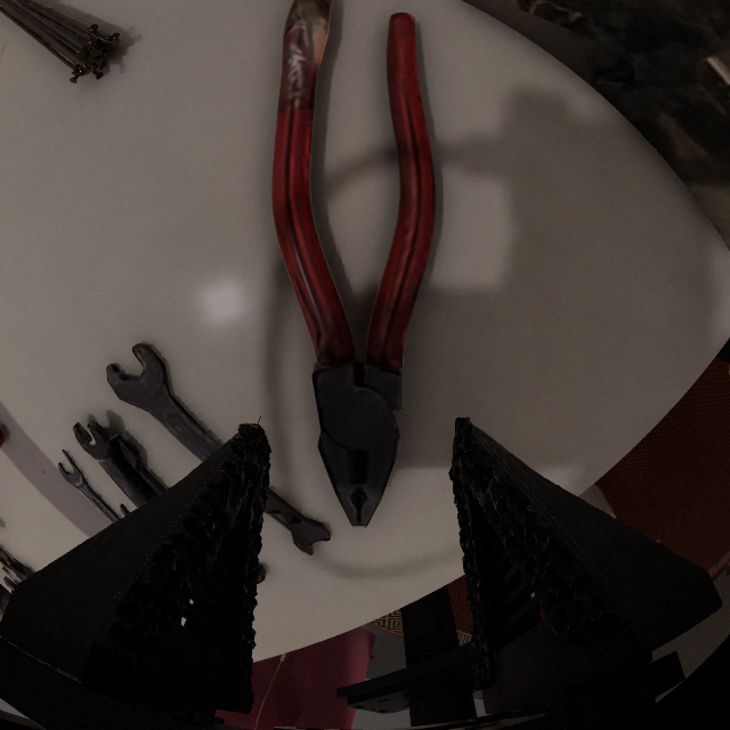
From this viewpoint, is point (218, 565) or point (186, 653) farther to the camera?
point (218, 565)

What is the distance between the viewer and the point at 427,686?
22.7 centimetres

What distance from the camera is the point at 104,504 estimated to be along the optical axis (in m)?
0.159

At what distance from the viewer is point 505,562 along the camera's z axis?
68mm

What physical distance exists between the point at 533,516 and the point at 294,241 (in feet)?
0.317

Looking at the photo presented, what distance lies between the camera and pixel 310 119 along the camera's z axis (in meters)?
0.094

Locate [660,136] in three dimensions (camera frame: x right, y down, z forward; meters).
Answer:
(0.122, -0.094, 0.089)

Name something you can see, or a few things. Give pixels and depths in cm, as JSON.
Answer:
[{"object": "wrench", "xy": [103, 451], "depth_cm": 13.3}, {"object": "red handled pliers", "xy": [350, 411], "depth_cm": 12.6}, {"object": "grey spanner", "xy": [186, 431], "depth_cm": 13.9}]

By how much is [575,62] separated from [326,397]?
162mm

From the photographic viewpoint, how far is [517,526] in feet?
0.185

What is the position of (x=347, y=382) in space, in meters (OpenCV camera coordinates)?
(-0.006, 0.006, 0.122)

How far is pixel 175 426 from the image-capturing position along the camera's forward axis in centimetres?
13.8

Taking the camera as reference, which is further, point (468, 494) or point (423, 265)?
point (423, 265)

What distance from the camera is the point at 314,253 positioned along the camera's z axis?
0.107m

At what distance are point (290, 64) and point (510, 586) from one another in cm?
15.8

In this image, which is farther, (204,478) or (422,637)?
(422,637)

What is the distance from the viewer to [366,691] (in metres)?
0.256
